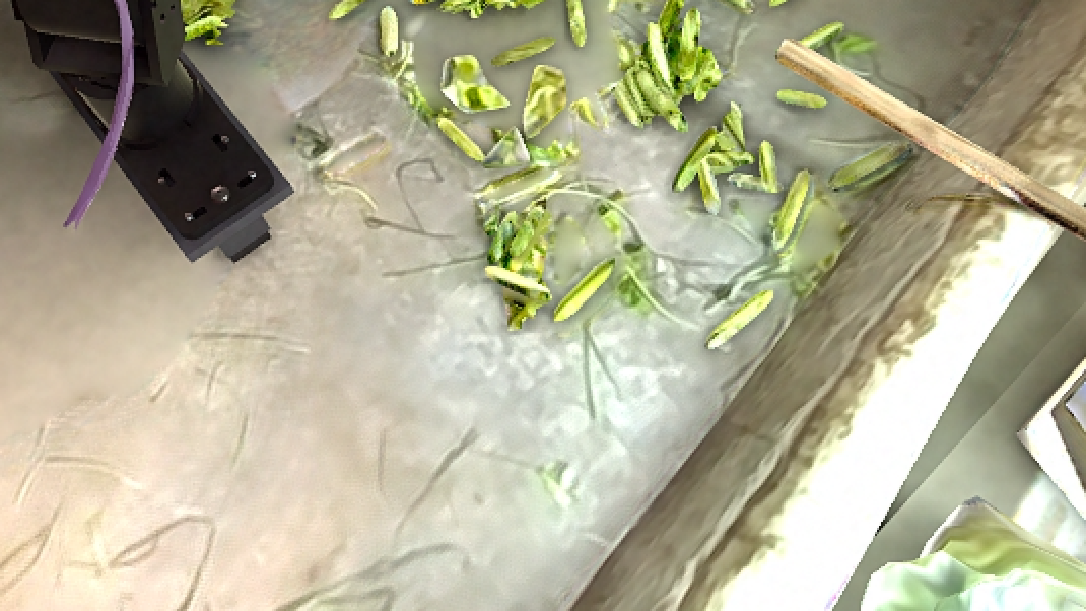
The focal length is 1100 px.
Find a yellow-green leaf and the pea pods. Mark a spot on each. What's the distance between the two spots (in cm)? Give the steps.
Yellow-green leaf: at (538, 112), depth ≈ 98.0 cm
Pea pods: at (668, 65), depth ≈ 98.2 cm
Offset in the image plane ≈ 12.4 cm
Depth offset = 98.2 - 98.0 = 0.2 cm
Distance = √(offset in the image plane² + depth offset²) = √(12.4² + 0.2²) = 12.4 cm
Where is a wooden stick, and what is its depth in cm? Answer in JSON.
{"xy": [951, 149], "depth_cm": 81.7}
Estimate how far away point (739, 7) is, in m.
1.031
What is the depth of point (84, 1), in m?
0.620
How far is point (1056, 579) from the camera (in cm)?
67.4
